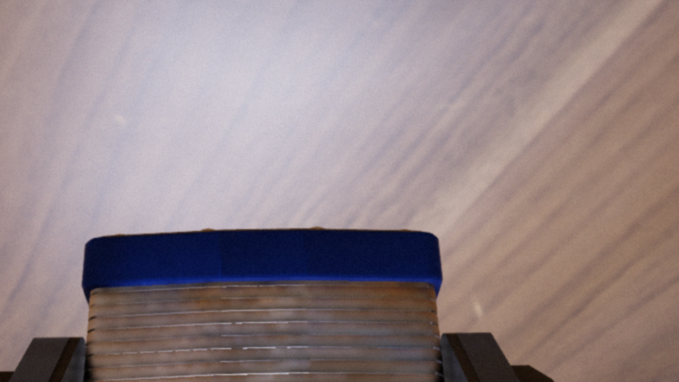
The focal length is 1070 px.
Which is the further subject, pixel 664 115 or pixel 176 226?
pixel 176 226

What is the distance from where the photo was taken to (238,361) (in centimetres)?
14.4

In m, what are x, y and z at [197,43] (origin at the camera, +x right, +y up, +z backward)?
(-0.031, 0.032, -0.232)

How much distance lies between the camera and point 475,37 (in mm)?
227

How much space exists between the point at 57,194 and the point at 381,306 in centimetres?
13.1

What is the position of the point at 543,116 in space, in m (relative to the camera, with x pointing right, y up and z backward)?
(0.045, 0.016, -0.237)

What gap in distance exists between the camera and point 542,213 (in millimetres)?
252

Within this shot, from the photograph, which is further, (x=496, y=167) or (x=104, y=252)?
(x=496, y=167)

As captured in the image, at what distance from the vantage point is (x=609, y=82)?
0.231 metres

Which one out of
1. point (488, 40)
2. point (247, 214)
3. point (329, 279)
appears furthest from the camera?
point (247, 214)

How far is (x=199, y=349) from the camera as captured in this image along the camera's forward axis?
145 millimetres

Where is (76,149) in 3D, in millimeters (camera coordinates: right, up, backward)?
(-62, 10, -249)

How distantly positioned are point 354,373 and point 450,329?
0.435 ft

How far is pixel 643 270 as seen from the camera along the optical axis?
260mm

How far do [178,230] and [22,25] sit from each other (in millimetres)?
62

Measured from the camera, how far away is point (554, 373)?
0.920ft

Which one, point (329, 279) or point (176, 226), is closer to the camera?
point (329, 279)

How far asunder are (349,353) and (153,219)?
0.407ft

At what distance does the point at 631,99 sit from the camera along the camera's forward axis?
0.233m

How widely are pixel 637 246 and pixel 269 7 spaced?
10.4 centimetres

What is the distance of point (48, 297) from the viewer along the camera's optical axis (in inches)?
10.87

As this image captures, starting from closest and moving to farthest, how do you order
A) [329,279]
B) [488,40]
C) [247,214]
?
1. [329,279]
2. [488,40]
3. [247,214]

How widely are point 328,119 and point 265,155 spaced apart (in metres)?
0.018
